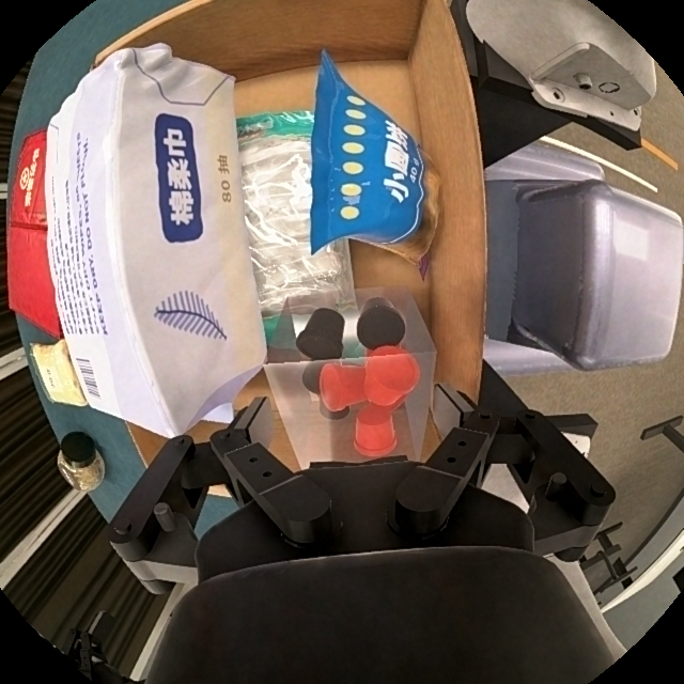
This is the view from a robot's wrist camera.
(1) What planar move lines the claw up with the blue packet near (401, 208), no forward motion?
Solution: right by 2.6 centimetres, up by 10.4 centimetres
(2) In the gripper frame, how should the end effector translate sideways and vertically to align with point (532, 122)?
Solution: right by 22.2 centimetres, up by 27.3 centimetres
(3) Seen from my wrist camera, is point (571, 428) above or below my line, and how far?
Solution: down by 8.4 centimetres
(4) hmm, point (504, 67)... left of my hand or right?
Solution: right
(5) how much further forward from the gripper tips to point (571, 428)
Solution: about 7.8 centimetres
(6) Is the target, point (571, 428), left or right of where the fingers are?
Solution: right
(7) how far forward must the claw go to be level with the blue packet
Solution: about 1.1 centimetres
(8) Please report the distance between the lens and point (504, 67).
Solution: about 14.2 centimetres
